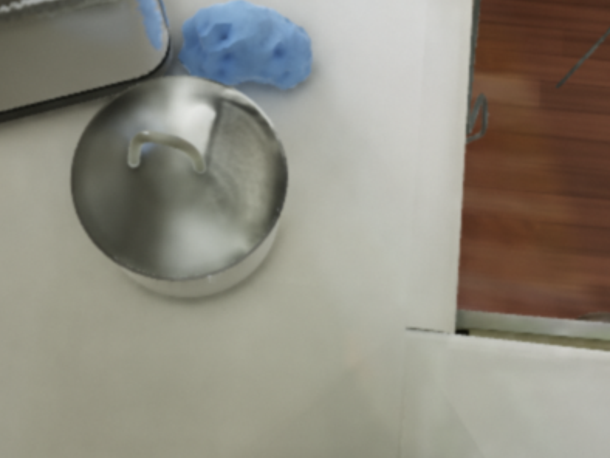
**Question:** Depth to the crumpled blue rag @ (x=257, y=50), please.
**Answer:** 92.1 centimetres

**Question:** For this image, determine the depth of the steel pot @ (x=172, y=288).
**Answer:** 87.9 centimetres

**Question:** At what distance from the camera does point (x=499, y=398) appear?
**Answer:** 90.9 centimetres

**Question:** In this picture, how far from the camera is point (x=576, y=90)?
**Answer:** 197.0 centimetres

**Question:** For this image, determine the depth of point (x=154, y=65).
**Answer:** 94.7 centimetres

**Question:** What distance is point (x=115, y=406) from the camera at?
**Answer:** 89.9 centimetres

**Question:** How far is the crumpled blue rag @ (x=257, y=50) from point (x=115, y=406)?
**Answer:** 34.0 centimetres

